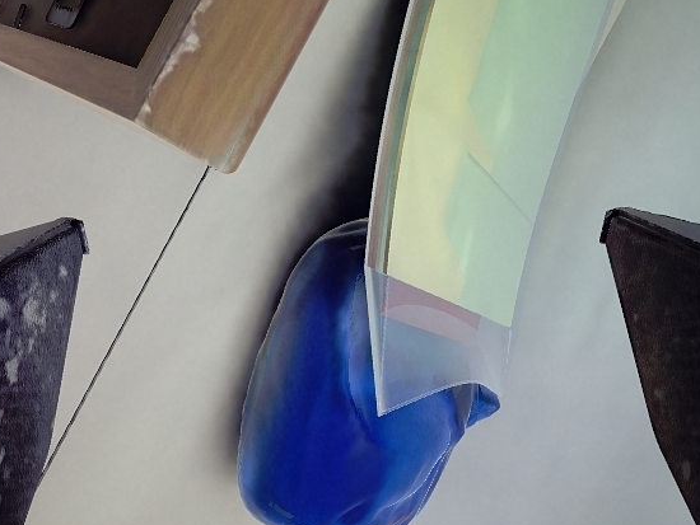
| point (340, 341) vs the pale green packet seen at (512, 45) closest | Point (340, 341) |
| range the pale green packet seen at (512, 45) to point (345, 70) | 4.2 in |
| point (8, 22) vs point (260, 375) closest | Point (8, 22) |
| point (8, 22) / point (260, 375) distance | 9.6 in |
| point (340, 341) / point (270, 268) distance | 2.5 in |
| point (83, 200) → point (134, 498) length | 7.2 in |
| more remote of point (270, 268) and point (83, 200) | Point (270, 268) |
